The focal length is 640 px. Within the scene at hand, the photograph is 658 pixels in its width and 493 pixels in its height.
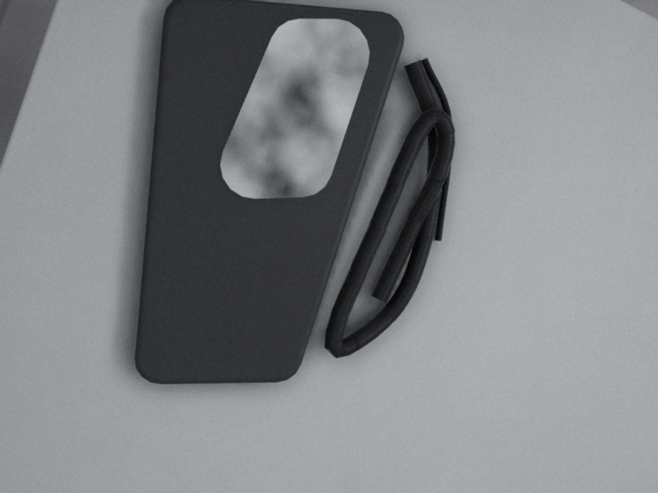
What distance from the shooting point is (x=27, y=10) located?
827mm

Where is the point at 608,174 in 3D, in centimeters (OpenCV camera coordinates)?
(10.7, -2.8, 24.3)

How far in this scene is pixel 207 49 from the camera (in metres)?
0.190

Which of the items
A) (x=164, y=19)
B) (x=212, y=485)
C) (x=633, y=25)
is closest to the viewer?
(x=164, y=19)

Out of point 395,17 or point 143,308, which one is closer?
point 143,308

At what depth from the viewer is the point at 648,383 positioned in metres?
0.258

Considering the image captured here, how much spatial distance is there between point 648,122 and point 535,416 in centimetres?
12.3

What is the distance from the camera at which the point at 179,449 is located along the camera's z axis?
208 mm

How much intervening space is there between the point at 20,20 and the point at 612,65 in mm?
796

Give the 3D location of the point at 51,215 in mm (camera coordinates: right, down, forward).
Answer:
(-80, -9, 191)

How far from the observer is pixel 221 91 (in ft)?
0.629

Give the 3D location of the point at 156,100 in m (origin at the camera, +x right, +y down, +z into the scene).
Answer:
(-0.050, -0.042, 0.189)

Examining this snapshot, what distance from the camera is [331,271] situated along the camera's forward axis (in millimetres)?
216

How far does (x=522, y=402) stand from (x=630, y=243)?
76 mm

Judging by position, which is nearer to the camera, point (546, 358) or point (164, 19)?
point (164, 19)

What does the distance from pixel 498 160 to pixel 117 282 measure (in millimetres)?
135

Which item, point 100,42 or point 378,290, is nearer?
point 100,42

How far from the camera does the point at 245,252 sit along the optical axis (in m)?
0.199

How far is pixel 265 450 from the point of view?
216 millimetres

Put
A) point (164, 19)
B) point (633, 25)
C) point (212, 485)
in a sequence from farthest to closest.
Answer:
point (633, 25) > point (212, 485) > point (164, 19)

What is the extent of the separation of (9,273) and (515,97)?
0.571 ft

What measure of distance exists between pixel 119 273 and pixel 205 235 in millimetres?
29

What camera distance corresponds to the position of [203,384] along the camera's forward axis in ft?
0.683
